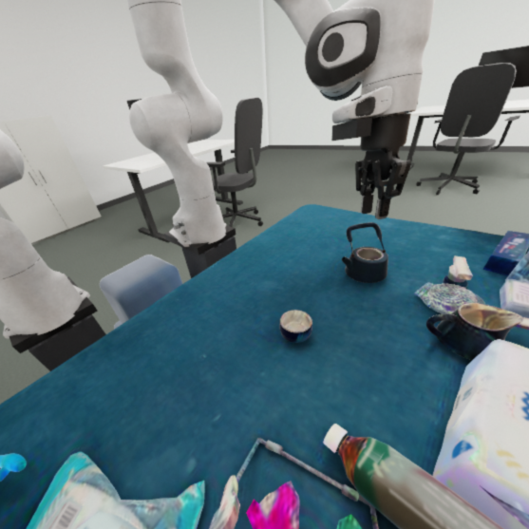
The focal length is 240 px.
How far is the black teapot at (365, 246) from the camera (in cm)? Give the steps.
Physical size ≈ 14.7 cm
Endpoints: (365, 223), (365, 282)
Size in the image = 282 - 223 = 59 px
Depth = focal length · physical size / size in the image = 240 · 14.7 / 59 = 59.8 cm
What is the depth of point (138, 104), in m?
0.560
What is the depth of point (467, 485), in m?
0.246
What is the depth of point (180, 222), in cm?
79.1
